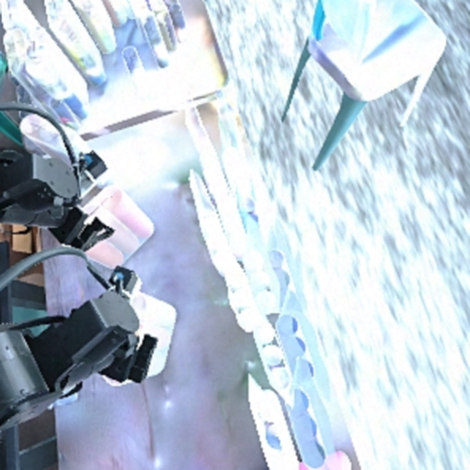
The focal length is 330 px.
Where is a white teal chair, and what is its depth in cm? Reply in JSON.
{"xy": [393, 41], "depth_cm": 118.6}
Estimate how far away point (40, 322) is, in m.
0.356
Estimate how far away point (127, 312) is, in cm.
38.3
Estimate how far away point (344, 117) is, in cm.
126.9
